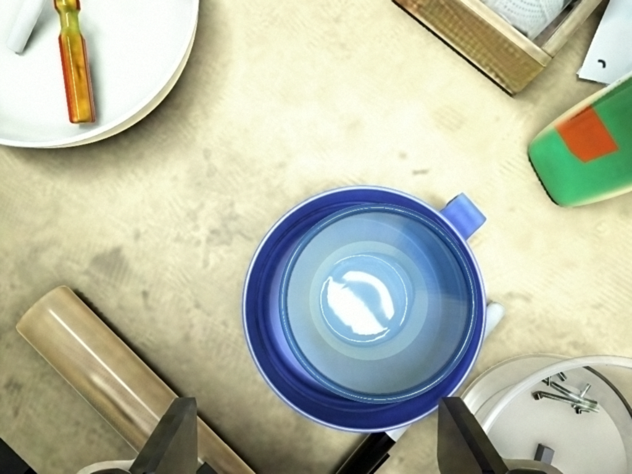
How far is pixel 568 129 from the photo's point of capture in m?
0.244

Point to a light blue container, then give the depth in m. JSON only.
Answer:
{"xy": [353, 274], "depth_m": 0.264}

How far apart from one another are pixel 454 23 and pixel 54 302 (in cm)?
24.4

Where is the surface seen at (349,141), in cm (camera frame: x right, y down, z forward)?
(1.8, -5.2, 27.9)

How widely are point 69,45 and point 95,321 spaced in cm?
13.4

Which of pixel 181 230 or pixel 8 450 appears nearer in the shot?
pixel 181 230

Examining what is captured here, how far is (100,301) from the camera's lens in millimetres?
269

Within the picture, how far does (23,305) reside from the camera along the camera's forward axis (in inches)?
10.56

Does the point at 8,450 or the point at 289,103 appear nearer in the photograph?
the point at 289,103

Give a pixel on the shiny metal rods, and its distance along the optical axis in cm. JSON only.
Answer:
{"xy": [586, 402], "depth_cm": 25.8}

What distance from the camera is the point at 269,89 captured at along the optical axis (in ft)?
0.924

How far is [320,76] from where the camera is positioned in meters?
0.283

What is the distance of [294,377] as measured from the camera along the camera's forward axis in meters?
0.257

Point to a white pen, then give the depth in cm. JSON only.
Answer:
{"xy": [13, 43], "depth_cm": 26.6}

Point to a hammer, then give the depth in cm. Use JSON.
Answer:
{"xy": [90, 352], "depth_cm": 24.3}

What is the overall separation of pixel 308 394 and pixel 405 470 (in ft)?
0.223

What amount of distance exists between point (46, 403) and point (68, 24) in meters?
0.190

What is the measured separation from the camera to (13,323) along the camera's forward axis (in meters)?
0.267

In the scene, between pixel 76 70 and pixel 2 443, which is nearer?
pixel 76 70

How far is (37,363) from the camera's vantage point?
0.265 m

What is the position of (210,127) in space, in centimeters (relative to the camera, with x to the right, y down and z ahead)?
(-5.7, -6.0, 27.9)
